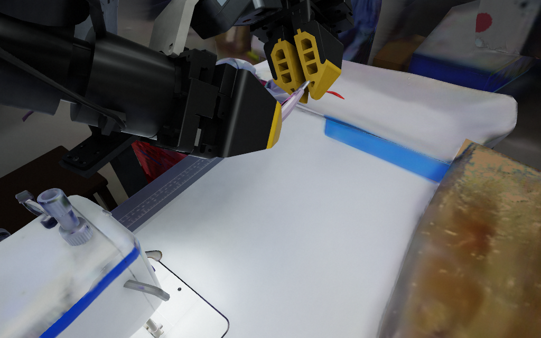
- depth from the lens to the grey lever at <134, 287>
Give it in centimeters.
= 26.3
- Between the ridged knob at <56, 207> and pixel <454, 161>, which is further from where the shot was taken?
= pixel <454, 161>
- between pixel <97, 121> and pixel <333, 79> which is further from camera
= pixel <333, 79>
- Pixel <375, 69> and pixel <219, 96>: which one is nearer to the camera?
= pixel <219, 96>
